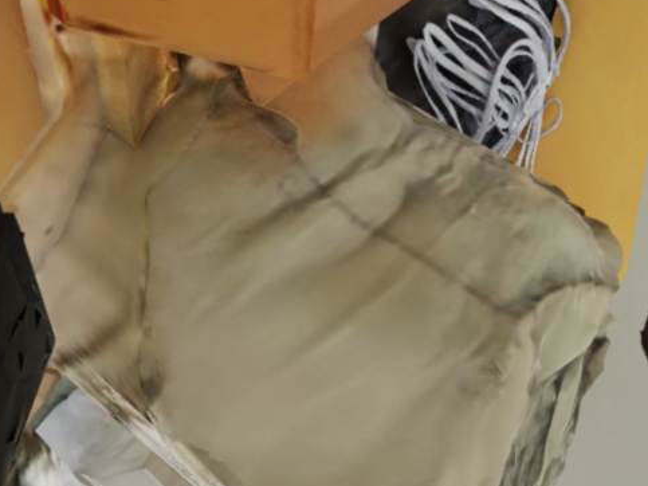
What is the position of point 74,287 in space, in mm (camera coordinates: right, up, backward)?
(-273, -49, -843)

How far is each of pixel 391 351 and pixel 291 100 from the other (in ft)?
0.88

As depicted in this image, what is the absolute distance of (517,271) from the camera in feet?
2.33

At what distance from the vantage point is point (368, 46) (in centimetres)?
89.6

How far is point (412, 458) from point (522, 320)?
162mm

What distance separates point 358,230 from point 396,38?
1.217 feet

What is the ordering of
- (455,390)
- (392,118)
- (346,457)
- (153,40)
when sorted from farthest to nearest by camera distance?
(392,118), (346,457), (455,390), (153,40)

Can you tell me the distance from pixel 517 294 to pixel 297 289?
0.673 ft

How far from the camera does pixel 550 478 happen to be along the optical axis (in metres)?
0.91

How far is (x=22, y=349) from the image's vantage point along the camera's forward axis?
0.10 metres

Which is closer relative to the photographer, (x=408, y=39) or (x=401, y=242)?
(x=401, y=242)

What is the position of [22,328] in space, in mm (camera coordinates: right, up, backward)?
(-40, -11, -104)

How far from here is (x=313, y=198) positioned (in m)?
0.75

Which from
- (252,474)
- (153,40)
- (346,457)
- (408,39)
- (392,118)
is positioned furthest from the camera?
(408,39)

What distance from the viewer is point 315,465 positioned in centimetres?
75.7

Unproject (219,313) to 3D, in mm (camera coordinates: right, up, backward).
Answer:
(-103, -70, -762)

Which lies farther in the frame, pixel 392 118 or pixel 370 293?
pixel 392 118

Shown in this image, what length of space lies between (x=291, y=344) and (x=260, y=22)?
1.028 ft

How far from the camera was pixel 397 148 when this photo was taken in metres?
0.81

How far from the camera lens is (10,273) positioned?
9.8cm

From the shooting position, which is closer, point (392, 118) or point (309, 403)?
point (309, 403)

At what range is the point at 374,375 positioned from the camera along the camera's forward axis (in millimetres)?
714

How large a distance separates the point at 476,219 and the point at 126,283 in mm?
372
